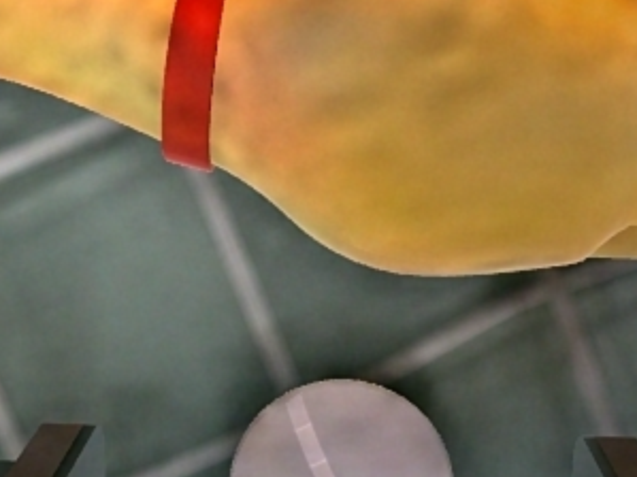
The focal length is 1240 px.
Q: Between the white round disc near (369, 475) and point (569, 69), which is at greater depth?
1: point (569, 69)
2: the white round disc near (369, 475)
A: 2
Q: If I'm looking through this camera, how far away is point (109, 43)?
1: 219 millimetres
2: 95 millimetres
3: 144 millimetres
A: 3
Q: Looking at this photo, would you say point (567, 137) is nearer to the camera than point (107, 412)?
1: Yes
2: No
A: 1
Q: How far off is the yellow rubber chicken near (548, 43) from point (109, 43)?
1: 50 millimetres
2: 106 millimetres
A: 1
Q: Kindly provide the distance between point (569, 69) and the white round disc near (369, 475).
1: 59 millimetres
2: 37 millimetres
3: 95 millimetres
A: 1
Q: Identify whichever of the yellow rubber chicken near (548, 43) and point (201, 461) lies farther from the camera.
1: point (201, 461)
2: the yellow rubber chicken near (548, 43)
A: 1
Q: Compute the depth of point (465, 15) in camera coordinates.
1: 135 millimetres
2: 45 millimetres
3: 234 millimetres
4: 77 millimetres
A: 1
